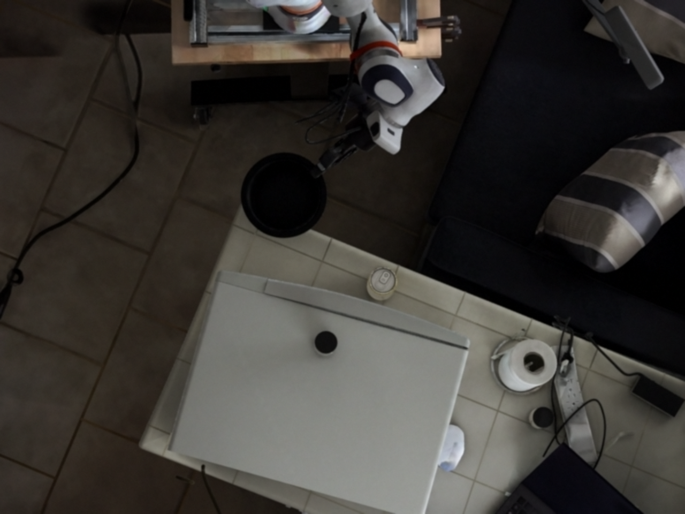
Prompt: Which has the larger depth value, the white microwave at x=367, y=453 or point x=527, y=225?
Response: point x=527, y=225

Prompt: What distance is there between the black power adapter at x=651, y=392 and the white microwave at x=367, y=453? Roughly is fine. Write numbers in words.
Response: two feet

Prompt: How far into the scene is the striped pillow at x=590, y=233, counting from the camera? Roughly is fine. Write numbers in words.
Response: sixteen feet

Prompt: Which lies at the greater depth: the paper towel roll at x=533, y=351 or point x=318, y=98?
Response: point x=318, y=98

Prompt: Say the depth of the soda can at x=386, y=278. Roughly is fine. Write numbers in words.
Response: fifteen feet

